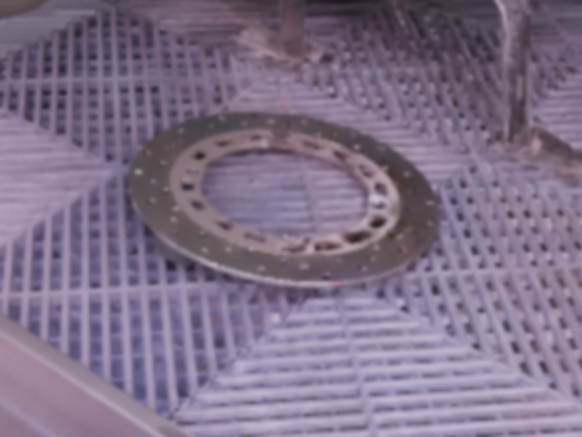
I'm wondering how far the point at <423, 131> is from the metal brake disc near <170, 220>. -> The straight-line distance between the metal brake disc near <170, 220> and the point at <423, 131> is 28.1 centimetres.
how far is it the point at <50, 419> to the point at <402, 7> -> Between the point at <50, 419> and the point at <402, 7>, the distance is 61.4 centimetres.
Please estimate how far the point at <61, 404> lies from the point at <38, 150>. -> The point at <38, 150> lies at a distance from the point at <61, 404> of about 30.1 centimetres.
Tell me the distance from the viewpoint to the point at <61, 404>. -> The point at <61, 404> appears at a camera distance of 60.5 centimetres.
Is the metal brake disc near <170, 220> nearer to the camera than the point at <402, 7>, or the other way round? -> Of the point at <402, 7> and the metal brake disc near <170, 220>, nearest the camera position is the metal brake disc near <170, 220>.
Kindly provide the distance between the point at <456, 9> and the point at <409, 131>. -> The point at <409, 131> lies at a distance from the point at <456, 9> of about 23.7 centimetres.
